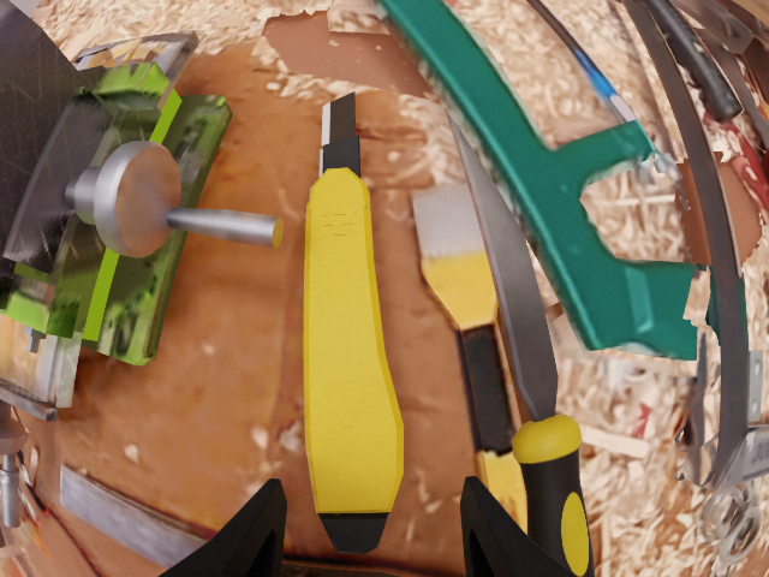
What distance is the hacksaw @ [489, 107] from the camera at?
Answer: Around 13.8 centimetres
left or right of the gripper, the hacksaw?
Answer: Right
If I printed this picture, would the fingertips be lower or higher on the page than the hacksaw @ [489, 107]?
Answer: Lower
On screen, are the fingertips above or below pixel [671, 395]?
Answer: Below
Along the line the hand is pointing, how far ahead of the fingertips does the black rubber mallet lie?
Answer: Around 14.2 centimetres
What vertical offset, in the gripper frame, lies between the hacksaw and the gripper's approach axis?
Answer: Up by 10.7 centimetres
